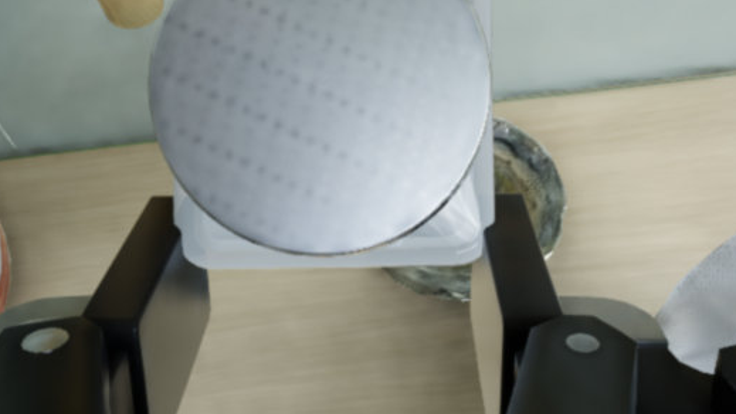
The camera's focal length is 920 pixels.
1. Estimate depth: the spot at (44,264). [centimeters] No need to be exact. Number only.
42
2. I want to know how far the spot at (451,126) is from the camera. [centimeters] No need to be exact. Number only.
10
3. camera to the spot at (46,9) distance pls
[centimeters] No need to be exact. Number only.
37
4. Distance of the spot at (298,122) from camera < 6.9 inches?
Yes
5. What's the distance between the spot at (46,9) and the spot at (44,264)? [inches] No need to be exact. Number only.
5
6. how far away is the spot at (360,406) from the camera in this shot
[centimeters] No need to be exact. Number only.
38
